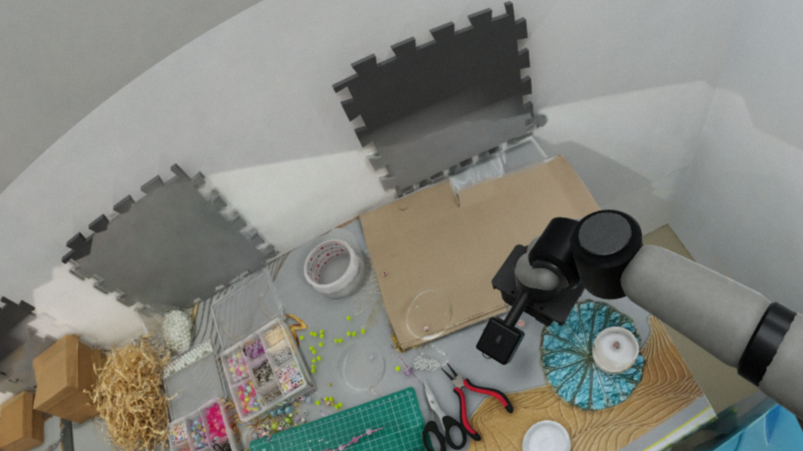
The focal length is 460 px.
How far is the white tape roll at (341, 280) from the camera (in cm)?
76.7
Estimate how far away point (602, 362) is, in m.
0.632
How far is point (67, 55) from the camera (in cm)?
38.8
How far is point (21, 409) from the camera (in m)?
0.769
